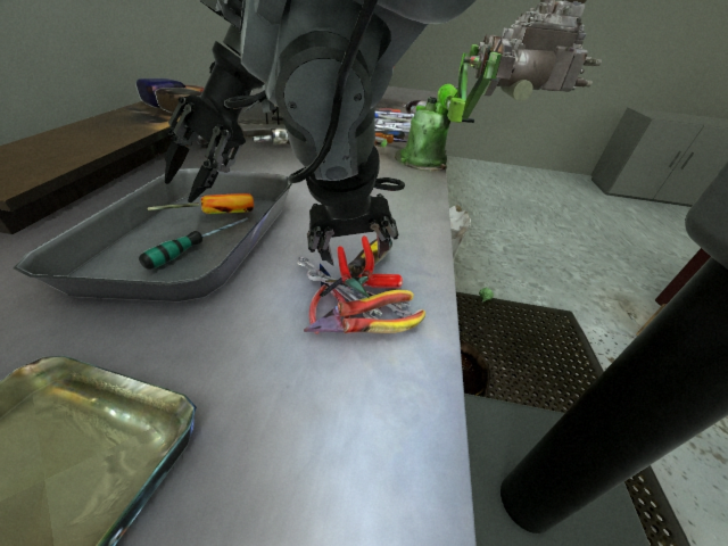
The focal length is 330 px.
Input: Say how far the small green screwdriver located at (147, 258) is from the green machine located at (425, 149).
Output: 70 cm
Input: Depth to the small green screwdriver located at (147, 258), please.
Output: 46 cm
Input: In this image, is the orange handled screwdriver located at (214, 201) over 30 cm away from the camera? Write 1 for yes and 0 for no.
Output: 1
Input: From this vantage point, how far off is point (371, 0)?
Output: 13 cm
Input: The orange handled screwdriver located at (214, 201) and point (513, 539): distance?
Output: 99 cm
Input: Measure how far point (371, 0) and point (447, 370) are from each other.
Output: 36 cm
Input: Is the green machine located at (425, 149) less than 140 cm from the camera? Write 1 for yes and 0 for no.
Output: 1
